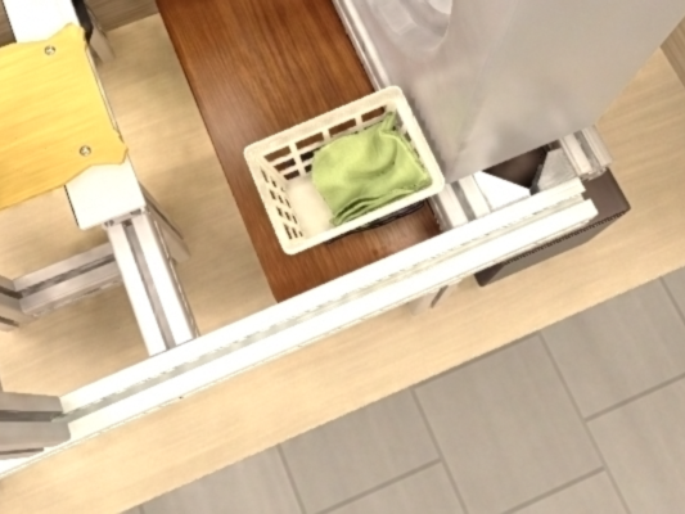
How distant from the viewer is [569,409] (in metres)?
1.38

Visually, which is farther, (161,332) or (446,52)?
(161,332)

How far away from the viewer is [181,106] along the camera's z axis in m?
0.77

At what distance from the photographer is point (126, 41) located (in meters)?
0.80

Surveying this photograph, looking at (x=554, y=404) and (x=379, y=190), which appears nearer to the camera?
(x=379, y=190)

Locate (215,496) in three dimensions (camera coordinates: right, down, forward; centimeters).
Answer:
(-26.2, 49.4, 134.0)

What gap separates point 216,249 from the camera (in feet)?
2.39

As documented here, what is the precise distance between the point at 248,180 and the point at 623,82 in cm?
33.2

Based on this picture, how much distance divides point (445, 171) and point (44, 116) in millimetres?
337

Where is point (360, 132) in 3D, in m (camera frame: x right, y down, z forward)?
(0.016, -0.108, 0.568)

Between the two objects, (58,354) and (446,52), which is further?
(58,354)

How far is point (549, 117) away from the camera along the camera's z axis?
508 mm

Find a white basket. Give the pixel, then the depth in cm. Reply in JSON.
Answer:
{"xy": [297, 190], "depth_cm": 60.1}

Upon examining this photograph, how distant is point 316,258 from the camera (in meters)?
0.59

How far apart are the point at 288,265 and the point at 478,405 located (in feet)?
2.99

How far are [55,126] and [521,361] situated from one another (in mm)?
1114

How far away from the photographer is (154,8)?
2.605 feet

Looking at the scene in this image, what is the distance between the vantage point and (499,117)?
1.512 feet
